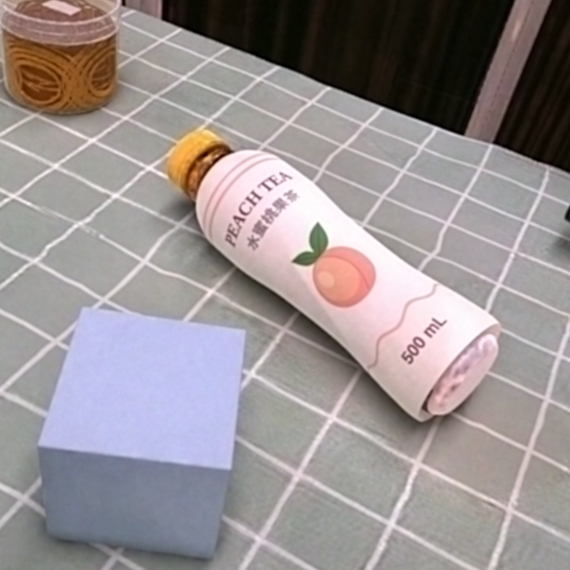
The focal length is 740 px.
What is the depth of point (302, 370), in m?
0.40
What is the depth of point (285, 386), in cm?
38.7
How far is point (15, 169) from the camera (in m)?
0.48
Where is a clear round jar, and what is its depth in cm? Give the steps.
Location: (77, 71)
Endpoints: (3, 66), (117, 73)
Span in the image = √((117 - 3)² + (73 - 66)²) = 114 px
Real span ≈ 7.8 cm
Distance from the camera = focal length · real span / span in the image = 740 · 7.8 / 114 = 50.6 cm
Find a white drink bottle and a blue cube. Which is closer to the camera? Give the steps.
White drink bottle: at (341, 267), depth ≈ 37.8 cm
Blue cube: at (154, 444), depth ≈ 26.8 cm
Comparison: 26.8 < 37.8
Answer: blue cube
